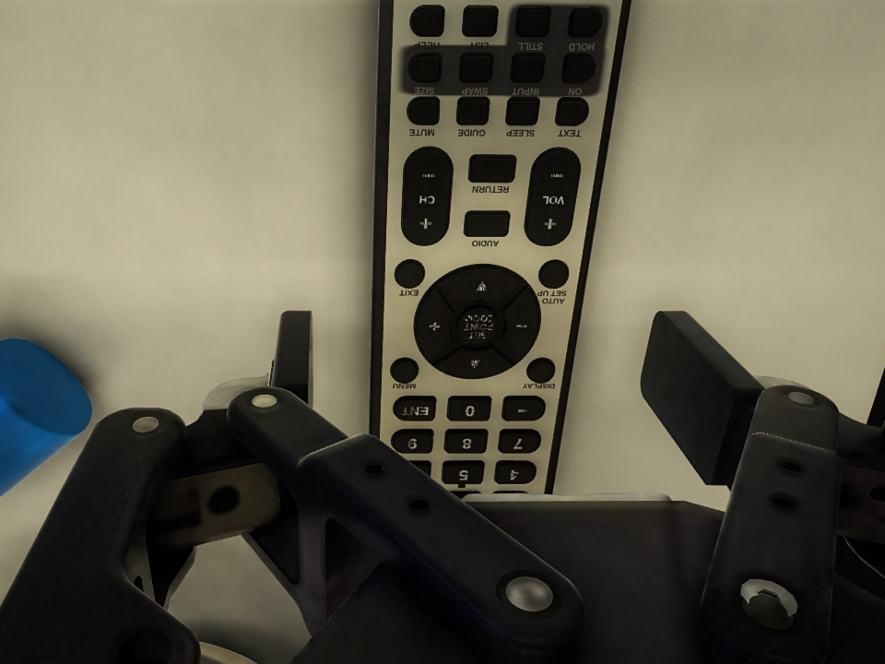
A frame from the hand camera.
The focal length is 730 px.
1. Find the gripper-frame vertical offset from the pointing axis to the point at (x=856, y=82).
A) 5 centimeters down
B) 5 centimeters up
B
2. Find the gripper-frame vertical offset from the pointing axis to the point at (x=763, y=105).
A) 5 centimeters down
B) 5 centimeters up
B
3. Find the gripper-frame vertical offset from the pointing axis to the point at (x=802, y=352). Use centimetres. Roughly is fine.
2 centimeters down
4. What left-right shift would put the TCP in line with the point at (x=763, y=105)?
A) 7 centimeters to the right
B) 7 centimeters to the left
A
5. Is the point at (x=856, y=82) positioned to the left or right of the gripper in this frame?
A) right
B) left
A
